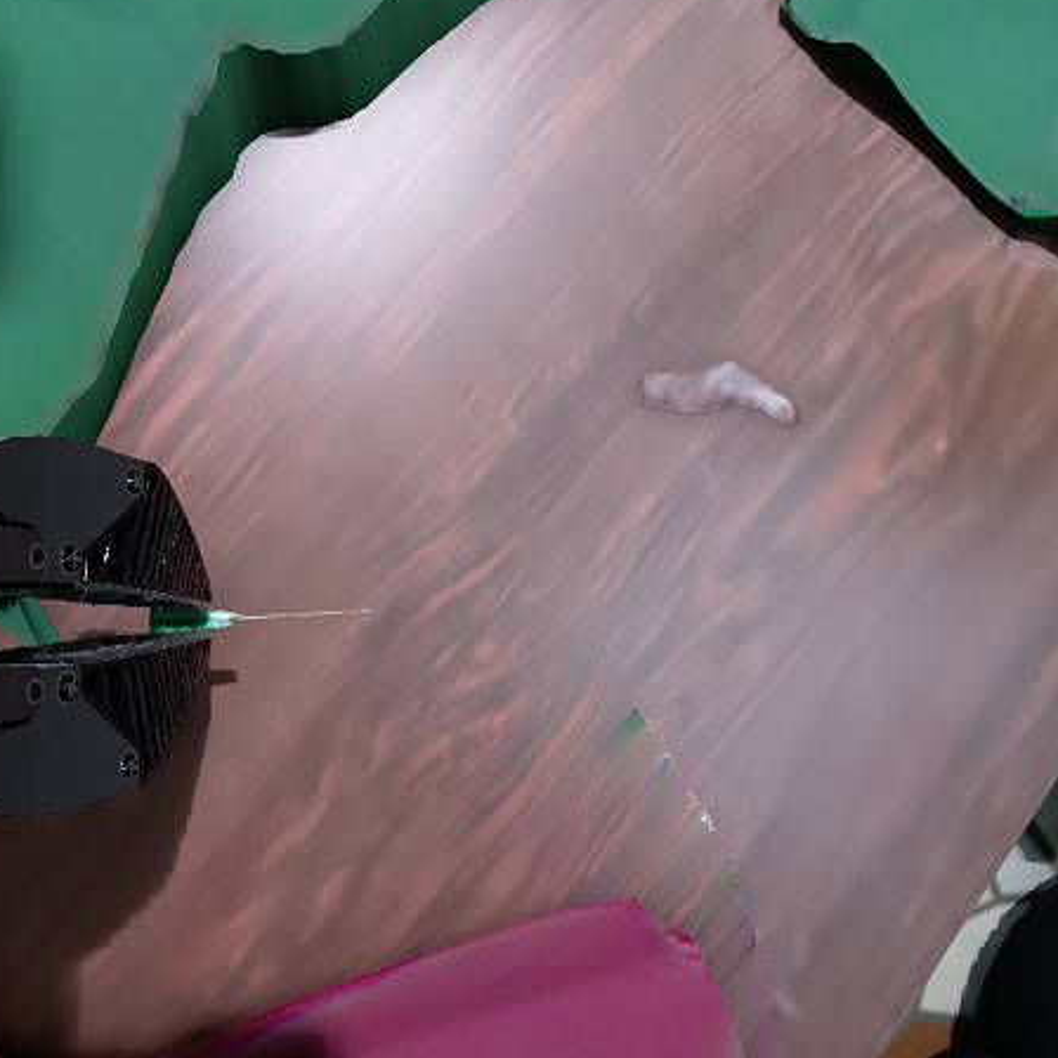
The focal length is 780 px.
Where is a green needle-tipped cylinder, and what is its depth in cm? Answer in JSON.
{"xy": [190, 622], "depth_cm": 19.6}
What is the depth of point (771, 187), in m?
0.27
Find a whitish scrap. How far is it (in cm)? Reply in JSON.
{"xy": [695, 390], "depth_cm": 26.0}
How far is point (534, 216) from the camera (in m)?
0.25
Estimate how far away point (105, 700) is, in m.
0.14
